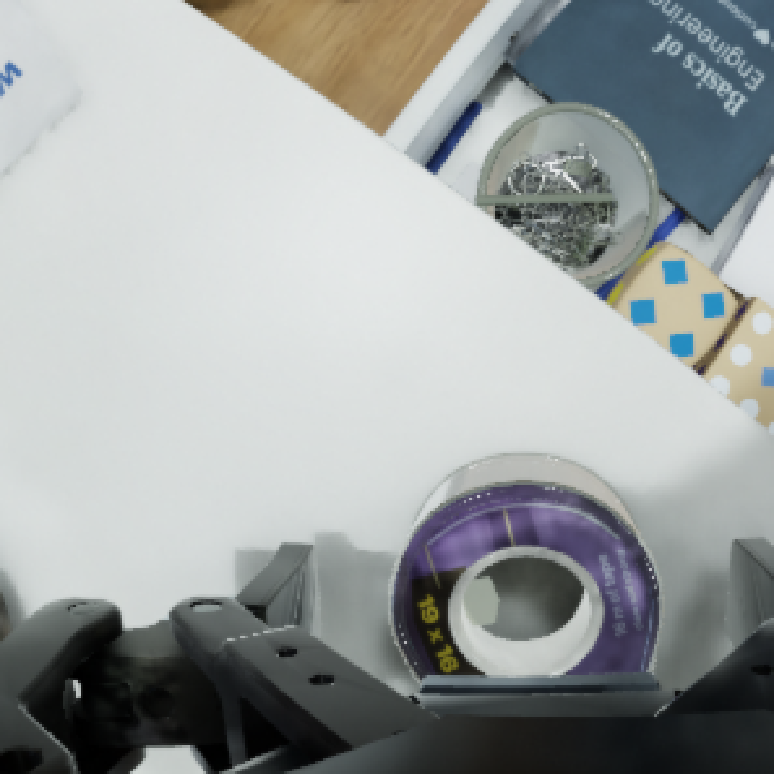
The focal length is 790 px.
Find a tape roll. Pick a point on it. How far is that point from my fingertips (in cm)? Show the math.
Where the fingertips would meet: at (524, 576), depth ≈ 16.8 cm
Tape roll: at (559, 522), depth ≈ 14.3 cm
Ahead = object depth − fingertip depth = 14.3 − 16.8 = -2.5 cm
Right of the fingertips ≈ 0.6 cm
Down from the fingertips ≈ -1.7 cm
Distance = √(ahead² + right² + down²) = √((-2.5)² + 0.6² + (-1.7)²) = 3.1 cm
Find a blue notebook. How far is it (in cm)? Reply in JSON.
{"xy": [665, 40], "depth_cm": 37.9}
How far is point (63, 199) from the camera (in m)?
0.165
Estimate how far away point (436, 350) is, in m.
0.166
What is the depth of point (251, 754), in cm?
8.7
